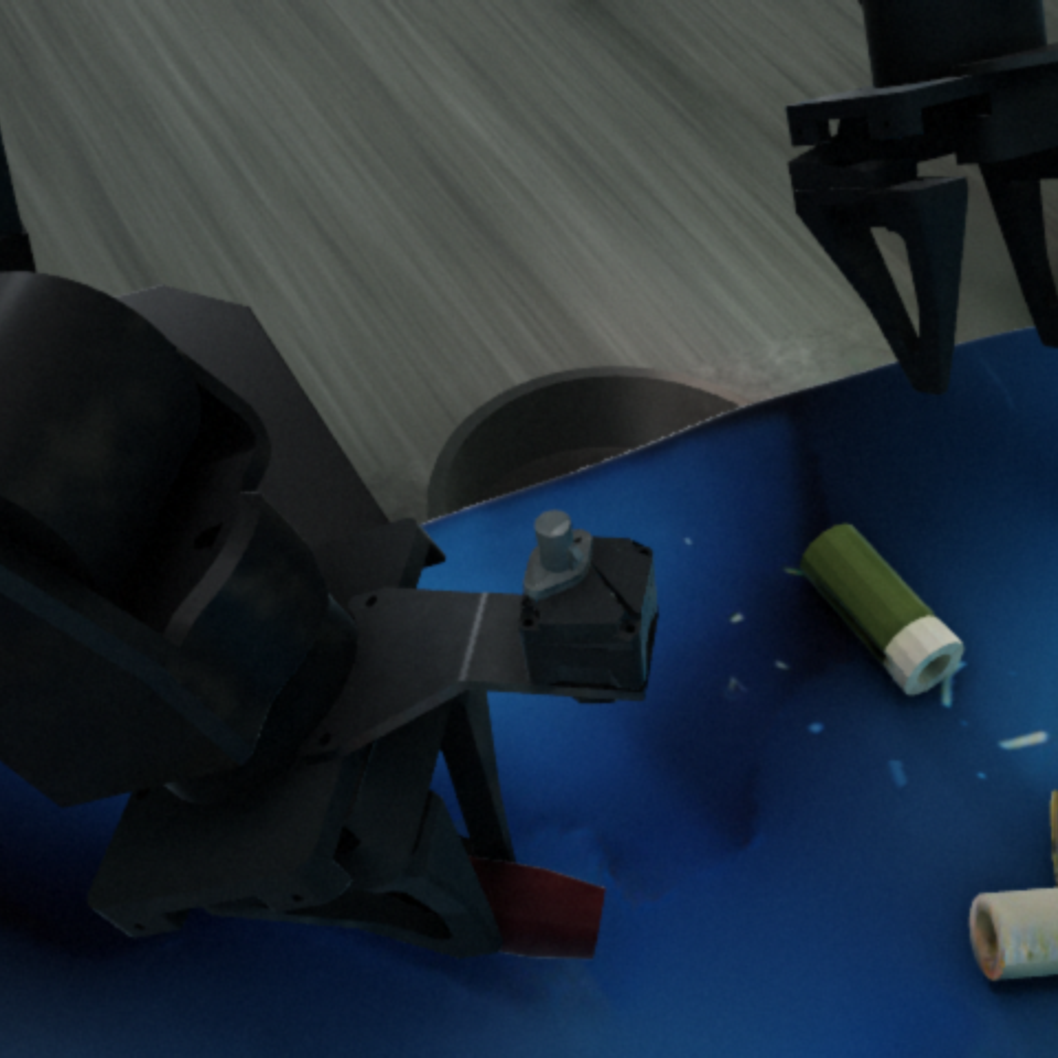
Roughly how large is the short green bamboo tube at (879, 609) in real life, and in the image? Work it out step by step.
True size ~ 6.8 cm
Endpoints: (814, 540), (943, 677)
Size in the image = sqrt((943 - 814)**2 + (677 - 540)**2) = 188 px
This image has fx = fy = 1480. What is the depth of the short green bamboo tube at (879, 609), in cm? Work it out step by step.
Depth = focal length * true size / size in the image = 1480 * 6.8 / 188 = 53.5 cm
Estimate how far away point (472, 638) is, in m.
0.32
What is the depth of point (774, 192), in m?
2.06
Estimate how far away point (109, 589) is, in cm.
28.6
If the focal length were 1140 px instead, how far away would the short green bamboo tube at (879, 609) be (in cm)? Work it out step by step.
Depth = focal length * true size / size in the image = 1140 * 6.8 / 188 = 41.2 cm
